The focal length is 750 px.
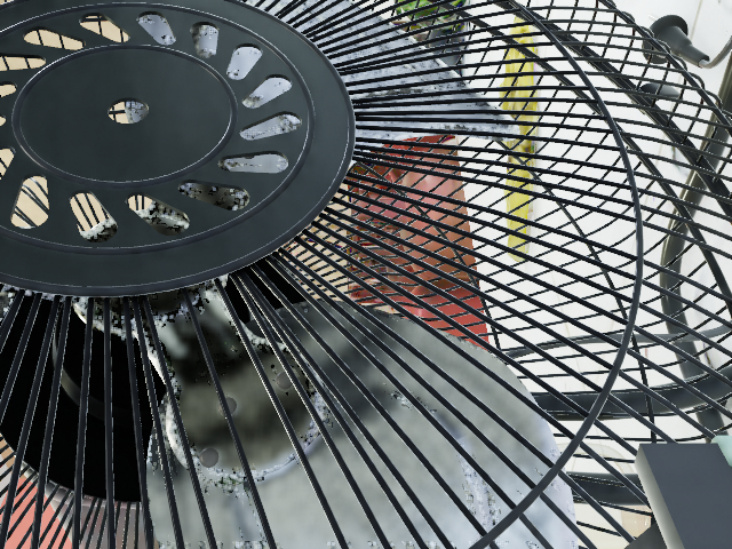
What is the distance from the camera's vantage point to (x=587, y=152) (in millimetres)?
728

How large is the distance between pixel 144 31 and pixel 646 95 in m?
0.152

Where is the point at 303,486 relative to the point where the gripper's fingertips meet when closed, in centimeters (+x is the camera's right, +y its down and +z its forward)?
(-0.4, 3.8, 10.6)

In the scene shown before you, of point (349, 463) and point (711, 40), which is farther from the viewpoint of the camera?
point (711, 40)

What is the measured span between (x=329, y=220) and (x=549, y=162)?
29.66 inches

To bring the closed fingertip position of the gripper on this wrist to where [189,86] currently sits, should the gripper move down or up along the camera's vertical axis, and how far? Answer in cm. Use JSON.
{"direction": "up", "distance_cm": 6.7}

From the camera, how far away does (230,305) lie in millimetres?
159

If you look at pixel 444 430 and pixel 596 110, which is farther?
pixel 596 110

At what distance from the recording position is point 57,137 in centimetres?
18.0

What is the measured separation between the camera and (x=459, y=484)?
0.193m

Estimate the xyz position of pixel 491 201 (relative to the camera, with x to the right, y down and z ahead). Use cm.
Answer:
(22.4, -13.0, 133.2)

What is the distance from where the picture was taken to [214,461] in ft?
0.652

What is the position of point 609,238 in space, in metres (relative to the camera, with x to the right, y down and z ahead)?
(0.215, -0.032, 0.659)

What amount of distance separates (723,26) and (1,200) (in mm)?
424

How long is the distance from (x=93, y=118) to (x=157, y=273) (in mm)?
53

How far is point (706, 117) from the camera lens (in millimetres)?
466

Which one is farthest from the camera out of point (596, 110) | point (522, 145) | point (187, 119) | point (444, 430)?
point (522, 145)

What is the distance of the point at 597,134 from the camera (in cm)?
69.4

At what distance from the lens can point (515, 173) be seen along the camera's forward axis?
1006 millimetres

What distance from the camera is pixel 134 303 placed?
0.156m

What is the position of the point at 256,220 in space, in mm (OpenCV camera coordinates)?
(-25, -13, 172)

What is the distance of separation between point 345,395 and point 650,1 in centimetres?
47.9

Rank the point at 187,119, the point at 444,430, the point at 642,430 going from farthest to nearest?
the point at 642,430 → the point at 187,119 → the point at 444,430

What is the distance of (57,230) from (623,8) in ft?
1.898

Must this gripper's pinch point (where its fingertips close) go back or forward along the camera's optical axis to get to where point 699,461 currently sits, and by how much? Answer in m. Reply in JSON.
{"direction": "back", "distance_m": 0.020}

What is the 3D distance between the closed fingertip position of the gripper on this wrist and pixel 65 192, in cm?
10.4

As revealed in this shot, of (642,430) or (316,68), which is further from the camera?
(642,430)
